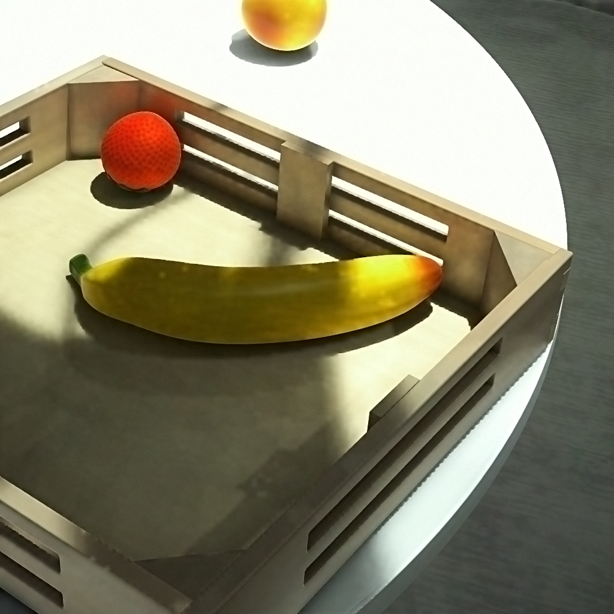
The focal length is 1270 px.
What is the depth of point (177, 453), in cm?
54.7
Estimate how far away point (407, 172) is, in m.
0.75
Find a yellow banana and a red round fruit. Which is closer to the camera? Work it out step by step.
Yellow banana: at (357, 293), depth ≈ 59.8 cm
Red round fruit: at (156, 150), depth ≈ 68.2 cm
Depths: 59.8 < 68.2
Closer: yellow banana
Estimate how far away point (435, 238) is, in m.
0.64
